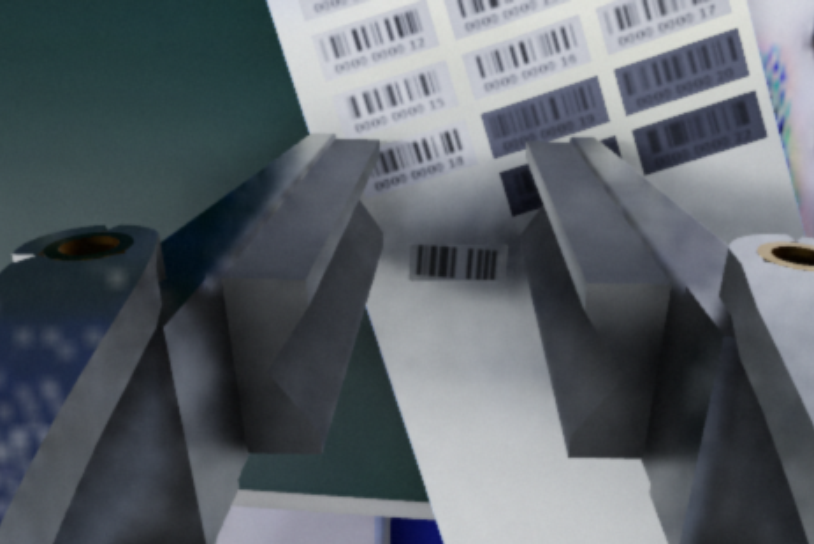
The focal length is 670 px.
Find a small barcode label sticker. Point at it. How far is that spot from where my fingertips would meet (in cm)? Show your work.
Where the fingertips would meet: pixel (452, 196), depth ≈ 11.8 cm
Small barcode label sticker: pixel (428, 264), depth ≈ 12.4 cm
Forward = object depth - fingertip depth = 12.4 - 11.8 = 0.6 cm
Right of the fingertips ≈ -0.4 cm
Down from the fingertips ≈ 1.1 cm
Distance = √(forward² + right² + down²) = √(0.6² + (-0.4)² + 1.1²) = 1.3 cm
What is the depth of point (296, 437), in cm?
6.7
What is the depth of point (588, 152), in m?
0.104
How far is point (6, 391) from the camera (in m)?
0.032
